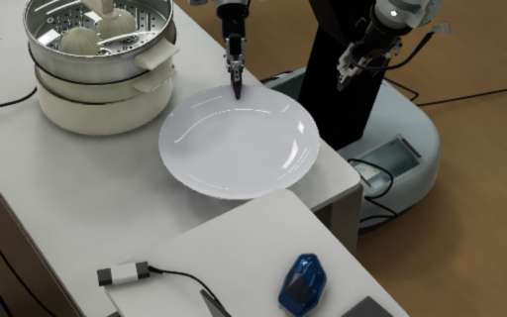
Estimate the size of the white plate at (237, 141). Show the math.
Actual span ≈ 30.9 cm
Edges: (158, 142), (319, 142)
Span in the image = 319 − 158 = 161 px
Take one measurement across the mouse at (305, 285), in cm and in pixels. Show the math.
Actual span ≈ 6.0 cm
Edges: (285, 277), (323, 292)
Span in the image = √((323 − 285)² + (292 − 277)²) = 41 px
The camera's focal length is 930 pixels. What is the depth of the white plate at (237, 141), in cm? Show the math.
Depth = focal length × actual span ÷ span in the image = 930 × 30.9 ÷ 161 = 178.5 cm
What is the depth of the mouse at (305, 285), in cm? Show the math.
Depth = focal length × actual span ÷ span in the image = 930 × 6.0 ÷ 41 = 136.1 cm
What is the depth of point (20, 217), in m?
1.73
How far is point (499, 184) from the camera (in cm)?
280.9
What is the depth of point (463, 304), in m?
2.49
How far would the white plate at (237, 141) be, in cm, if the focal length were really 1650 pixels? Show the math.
Depth = focal length × actual span ÷ span in the image = 1650 × 30.9 ÷ 161 = 316.7 cm
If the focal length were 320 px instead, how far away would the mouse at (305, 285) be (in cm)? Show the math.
Depth = focal length × actual span ÷ span in the image = 320 × 6.0 ÷ 41 = 46.8 cm
